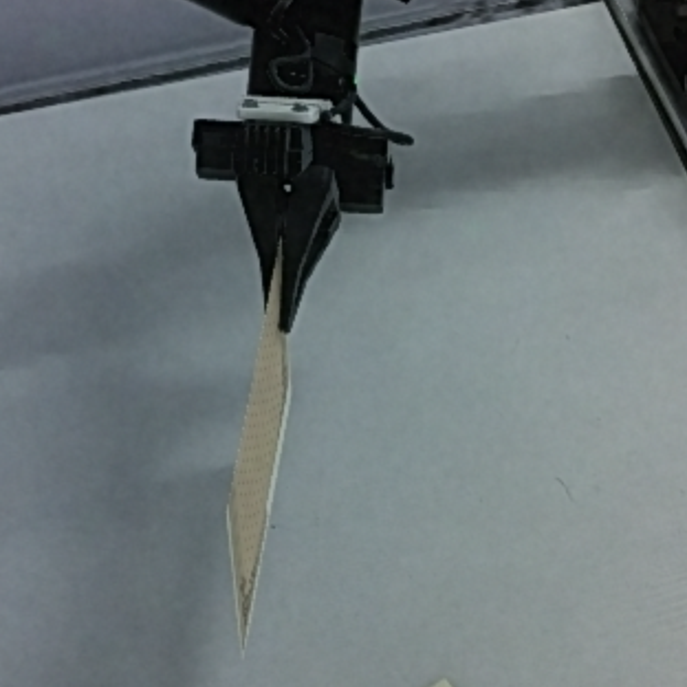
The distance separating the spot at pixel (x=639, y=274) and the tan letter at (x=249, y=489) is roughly 0.36 m.
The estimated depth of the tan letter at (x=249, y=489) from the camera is 1.24 m.
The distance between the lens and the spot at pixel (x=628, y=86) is 1.61 m.
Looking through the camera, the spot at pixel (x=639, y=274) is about 1.50 m away.
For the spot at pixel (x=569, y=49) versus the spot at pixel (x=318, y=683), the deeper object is the spot at pixel (x=569, y=49).
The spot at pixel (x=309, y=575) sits 1.36 m from the camera.
